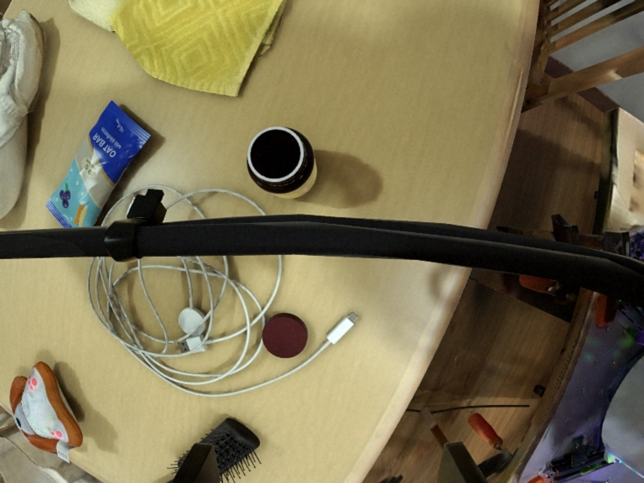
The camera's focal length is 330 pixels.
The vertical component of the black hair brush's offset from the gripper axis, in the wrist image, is 5.2 in down.
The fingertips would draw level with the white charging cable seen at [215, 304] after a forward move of 6.4 in.
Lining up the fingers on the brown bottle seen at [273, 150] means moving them 1.7 in to the left and 6.1 in up.
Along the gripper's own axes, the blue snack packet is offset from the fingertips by 9.1 in to the left, 5.7 in up and 6.0 in forward.
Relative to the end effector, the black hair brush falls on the left.
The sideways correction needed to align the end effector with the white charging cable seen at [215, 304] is 3.7 in to the left.
